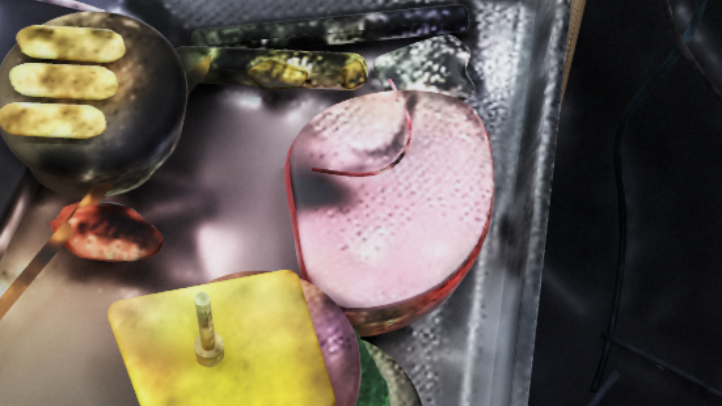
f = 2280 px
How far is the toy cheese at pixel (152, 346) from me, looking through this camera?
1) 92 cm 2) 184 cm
1) 92 cm
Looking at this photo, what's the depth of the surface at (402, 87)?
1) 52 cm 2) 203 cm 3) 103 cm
3) 103 cm
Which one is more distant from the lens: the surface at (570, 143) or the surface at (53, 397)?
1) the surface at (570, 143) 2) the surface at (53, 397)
1) the surface at (570, 143)
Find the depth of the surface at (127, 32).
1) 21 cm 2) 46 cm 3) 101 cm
3) 101 cm
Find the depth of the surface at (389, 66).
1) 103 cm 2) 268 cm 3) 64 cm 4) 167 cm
1) 103 cm
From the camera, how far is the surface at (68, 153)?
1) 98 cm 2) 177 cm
1) 98 cm
